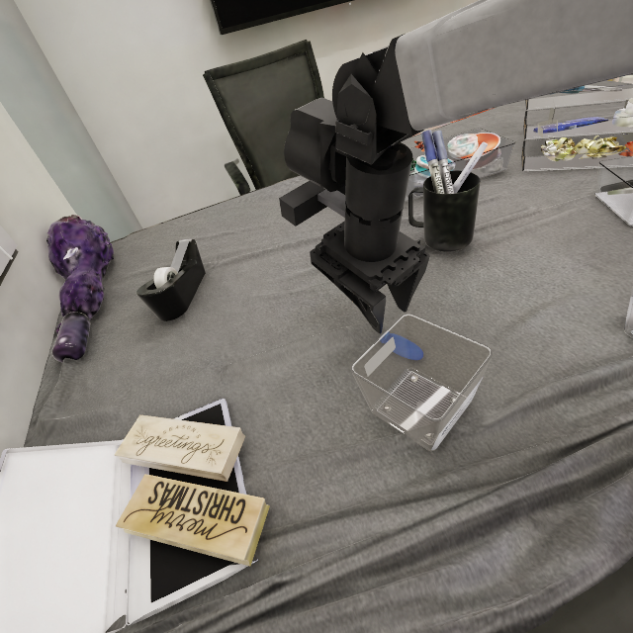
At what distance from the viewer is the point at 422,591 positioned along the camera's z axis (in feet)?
0.93

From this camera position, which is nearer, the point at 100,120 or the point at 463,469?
the point at 463,469

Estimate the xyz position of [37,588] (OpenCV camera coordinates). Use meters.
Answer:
(-0.239, 0.233, 0.315)

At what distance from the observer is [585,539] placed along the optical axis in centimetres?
28.3

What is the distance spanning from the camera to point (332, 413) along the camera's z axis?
42.6 cm

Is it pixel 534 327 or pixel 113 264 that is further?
pixel 113 264

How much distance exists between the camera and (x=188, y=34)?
165.9 centimetres

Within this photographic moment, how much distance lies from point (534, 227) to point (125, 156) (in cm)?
191.6

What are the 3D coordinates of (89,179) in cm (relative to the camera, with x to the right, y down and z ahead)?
(-113.7, -68.6, 184.8)

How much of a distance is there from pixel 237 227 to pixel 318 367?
47.5cm

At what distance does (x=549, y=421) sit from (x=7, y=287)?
0.77 m

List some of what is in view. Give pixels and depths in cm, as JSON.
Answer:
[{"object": "gold gift bow", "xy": [604, 143], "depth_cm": 69.4}, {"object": "purple umbrella", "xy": [70, 238], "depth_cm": 74.5}, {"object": "marker", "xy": [433, 157], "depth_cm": 57.3}, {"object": "wooden block", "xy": [226, 535], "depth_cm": 31.9}, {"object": "clear container", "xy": [408, 410], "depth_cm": 32.7}, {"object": "black mug", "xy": [444, 222], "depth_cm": 56.8}]

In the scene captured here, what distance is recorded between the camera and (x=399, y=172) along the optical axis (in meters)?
0.31

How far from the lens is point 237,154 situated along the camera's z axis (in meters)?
2.03

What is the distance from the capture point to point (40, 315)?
0.64 meters

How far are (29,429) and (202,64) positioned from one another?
72.13 inches

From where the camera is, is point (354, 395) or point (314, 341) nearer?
point (354, 395)

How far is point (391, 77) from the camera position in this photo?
0.24 m
